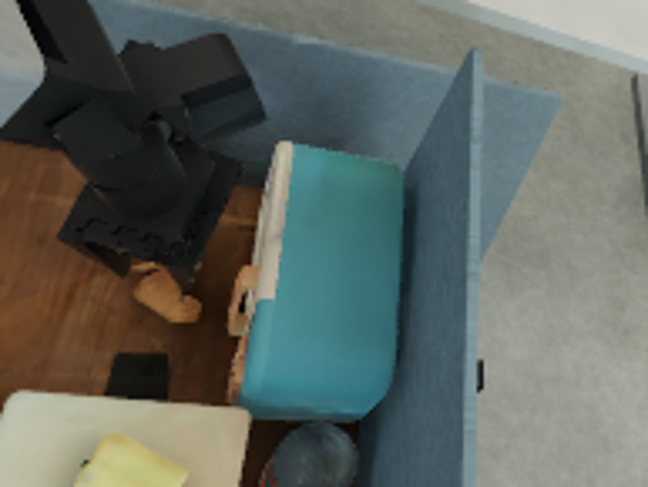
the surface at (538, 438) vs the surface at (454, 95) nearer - the surface at (454, 95)
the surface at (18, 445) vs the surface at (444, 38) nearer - the surface at (18, 445)
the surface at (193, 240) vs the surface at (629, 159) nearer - the surface at (193, 240)
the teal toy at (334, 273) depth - 23.8 in
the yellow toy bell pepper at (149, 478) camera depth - 21.0 in
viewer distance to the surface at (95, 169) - 21.2 in
